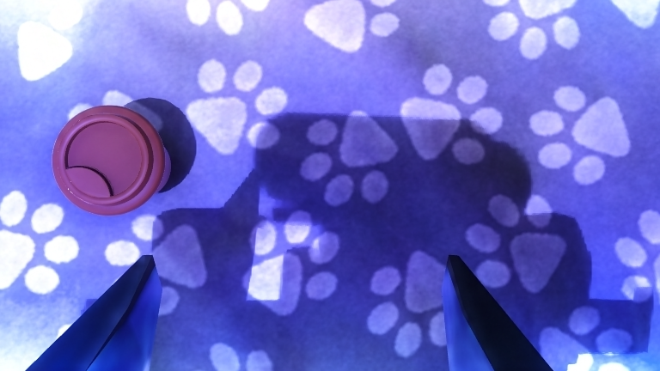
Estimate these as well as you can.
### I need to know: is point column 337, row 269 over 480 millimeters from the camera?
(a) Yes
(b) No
b

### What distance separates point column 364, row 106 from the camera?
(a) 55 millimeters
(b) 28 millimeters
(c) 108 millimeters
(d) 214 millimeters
d

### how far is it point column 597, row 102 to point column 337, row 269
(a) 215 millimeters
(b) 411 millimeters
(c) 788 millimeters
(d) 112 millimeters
d

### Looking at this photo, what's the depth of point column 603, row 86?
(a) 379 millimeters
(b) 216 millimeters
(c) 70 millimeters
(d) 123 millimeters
b

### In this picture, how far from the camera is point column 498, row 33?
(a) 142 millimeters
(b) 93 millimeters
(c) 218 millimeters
c

